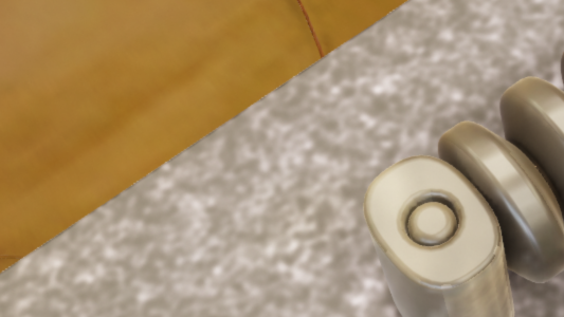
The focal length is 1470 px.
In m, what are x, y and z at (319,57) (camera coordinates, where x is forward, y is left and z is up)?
(1.335, -0.034, 0.092)

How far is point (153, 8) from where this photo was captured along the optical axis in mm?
1400

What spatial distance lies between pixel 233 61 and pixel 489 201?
1.123 m

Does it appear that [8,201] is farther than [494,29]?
Yes

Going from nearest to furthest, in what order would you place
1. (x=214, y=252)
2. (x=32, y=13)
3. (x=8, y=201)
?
(x=214, y=252), (x=8, y=201), (x=32, y=13)

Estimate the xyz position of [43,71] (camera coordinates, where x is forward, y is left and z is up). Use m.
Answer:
(1.391, 0.222, 0.082)

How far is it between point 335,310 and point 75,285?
0.166 feet

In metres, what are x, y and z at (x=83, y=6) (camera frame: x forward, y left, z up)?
(1.418, 0.190, 0.145)

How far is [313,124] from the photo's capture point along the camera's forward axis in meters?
0.286

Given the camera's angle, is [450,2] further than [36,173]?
No

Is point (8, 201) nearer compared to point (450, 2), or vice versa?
point (450, 2)

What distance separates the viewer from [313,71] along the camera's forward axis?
292mm

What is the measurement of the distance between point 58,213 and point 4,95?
145 millimetres

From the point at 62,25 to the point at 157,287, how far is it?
116.1 cm

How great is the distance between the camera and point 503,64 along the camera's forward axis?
28.4 cm

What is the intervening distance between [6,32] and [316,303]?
1194mm

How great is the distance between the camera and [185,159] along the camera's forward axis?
0.289 m

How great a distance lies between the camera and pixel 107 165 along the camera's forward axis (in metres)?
1.326

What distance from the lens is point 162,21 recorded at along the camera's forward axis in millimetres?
1390

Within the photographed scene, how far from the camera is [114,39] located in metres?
1.392

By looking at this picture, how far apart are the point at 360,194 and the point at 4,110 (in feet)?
3.725

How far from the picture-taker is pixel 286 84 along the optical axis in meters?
0.292

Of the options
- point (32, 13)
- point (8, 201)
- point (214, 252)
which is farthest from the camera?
point (32, 13)
